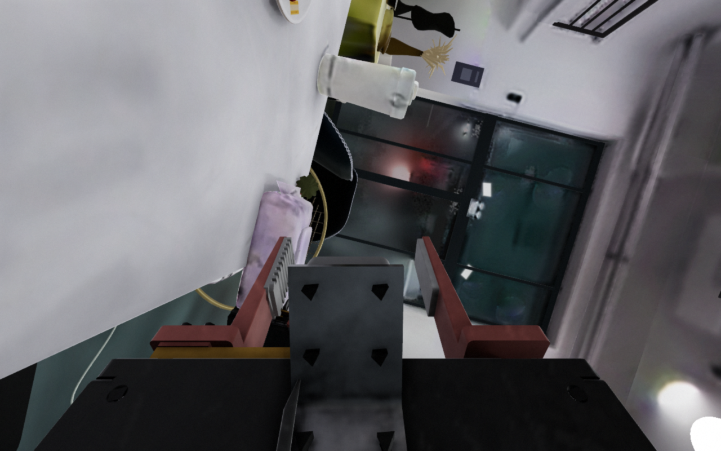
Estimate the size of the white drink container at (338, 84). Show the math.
Real span ~ 13.4 cm
Edge pixels: (318, 72), (395, 91)
Span in pixels = sqrt((395 - 318)**2 + (91 - 72)**2) = 79 px
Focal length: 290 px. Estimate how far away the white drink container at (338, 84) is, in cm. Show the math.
Depth = focal length * real span / span in pixels = 290 * 13.4 / 79 = 49.2 cm
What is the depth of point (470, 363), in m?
0.083
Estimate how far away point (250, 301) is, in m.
0.120
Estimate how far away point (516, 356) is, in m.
0.097
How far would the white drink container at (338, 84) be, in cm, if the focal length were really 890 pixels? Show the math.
Depth = focal length * real span / span in pixels = 890 * 13.4 / 79 = 151.0 cm
